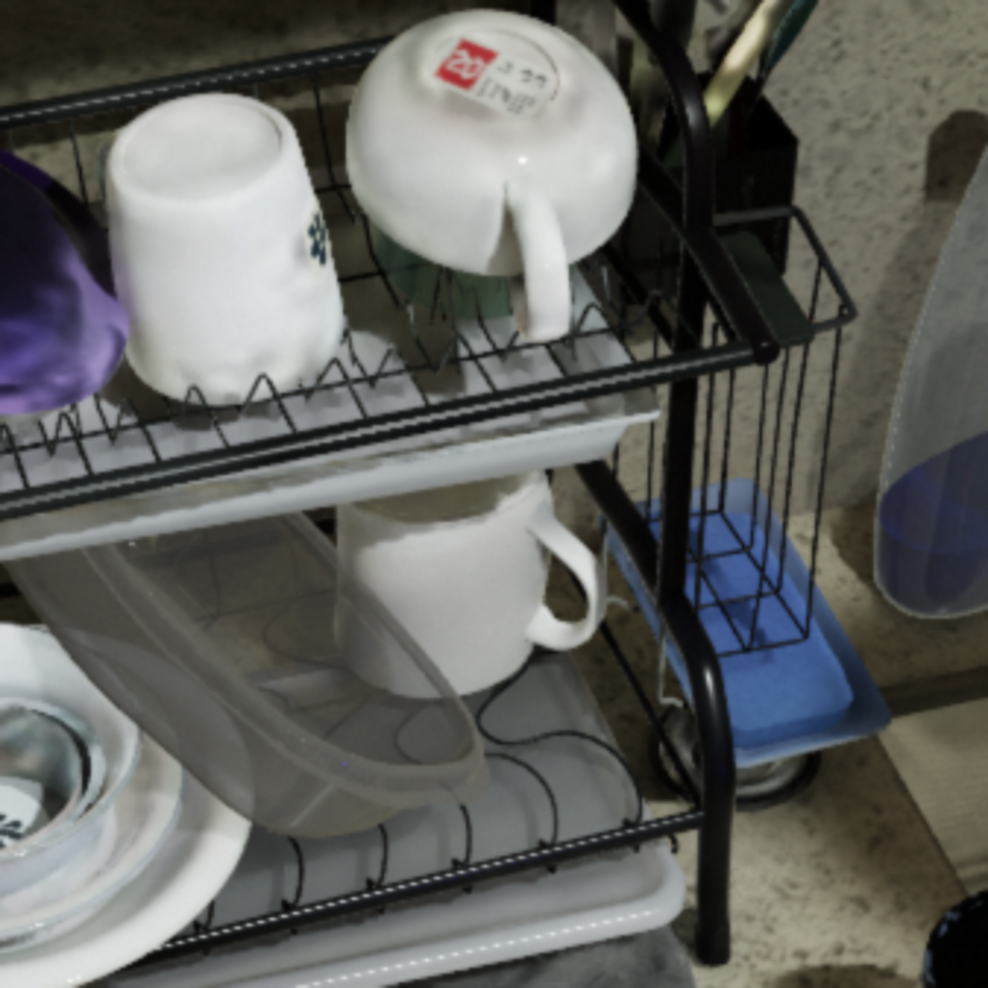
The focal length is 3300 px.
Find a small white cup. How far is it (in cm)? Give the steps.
Pixel: (250, 227)
Edges: (111, 267), (325, 230)
Span in the image = sqrt((325 - 111)^2 + (267 - 230)^2) = 217 px
Real span: about 8.1 cm
Distance = focal length * real span / span in the image = 3300 * 8.1 / 217 = 123.2 cm
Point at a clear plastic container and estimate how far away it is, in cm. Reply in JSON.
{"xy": [165, 637], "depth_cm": 129.3}
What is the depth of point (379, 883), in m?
1.372
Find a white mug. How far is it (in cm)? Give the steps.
Pixel: (441, 107)
Edges: (375, 57), (610, 234)
Span in the image = sqrt((610 - 375)^2 + (234 - 57)^2) = 294 px
Real span: about 11.1 cm
Distance = focal length * real span / span in the image = 3300 * 11.1 / 294 = 124.6 cm
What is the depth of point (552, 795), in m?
1.417
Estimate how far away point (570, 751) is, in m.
1.469
